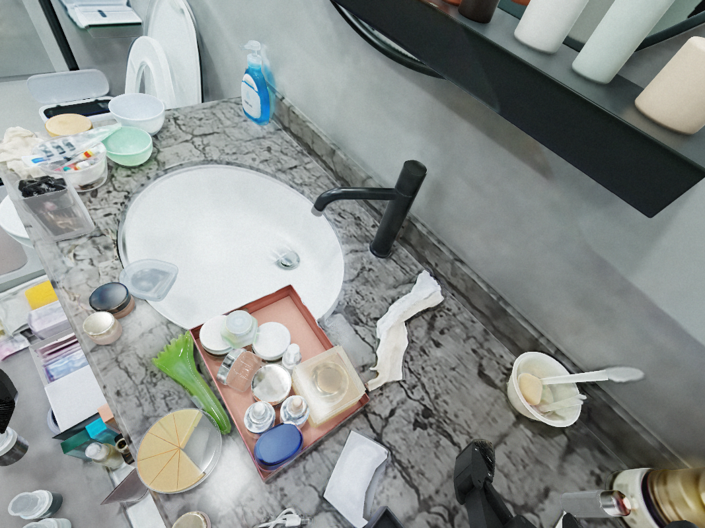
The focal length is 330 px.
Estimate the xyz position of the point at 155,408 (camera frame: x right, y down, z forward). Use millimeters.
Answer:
(-250, 185, 431)

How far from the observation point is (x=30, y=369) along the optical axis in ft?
2.50

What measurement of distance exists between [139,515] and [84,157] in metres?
0.67

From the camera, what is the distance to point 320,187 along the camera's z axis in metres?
0.74

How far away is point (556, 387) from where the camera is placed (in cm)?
51.8

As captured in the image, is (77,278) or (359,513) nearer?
(359,513)

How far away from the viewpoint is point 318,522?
394 mm

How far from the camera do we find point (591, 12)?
1.022 ft

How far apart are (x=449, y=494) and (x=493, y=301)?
29.6 cm

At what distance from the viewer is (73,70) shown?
143.1cm

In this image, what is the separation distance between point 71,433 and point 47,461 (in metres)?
0.11

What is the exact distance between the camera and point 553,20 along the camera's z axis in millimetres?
279

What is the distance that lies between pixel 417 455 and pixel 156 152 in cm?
74.3

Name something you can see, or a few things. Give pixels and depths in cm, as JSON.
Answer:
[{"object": "white cup", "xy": [561, 401], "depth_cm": 47.9}]

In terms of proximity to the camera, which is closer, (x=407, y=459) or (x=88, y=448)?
(x=407, y=459)

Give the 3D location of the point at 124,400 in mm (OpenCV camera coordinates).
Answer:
(-288, 173, 430)

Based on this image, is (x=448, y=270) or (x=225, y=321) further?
(x=448, y=270)

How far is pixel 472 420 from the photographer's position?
1.643 feet
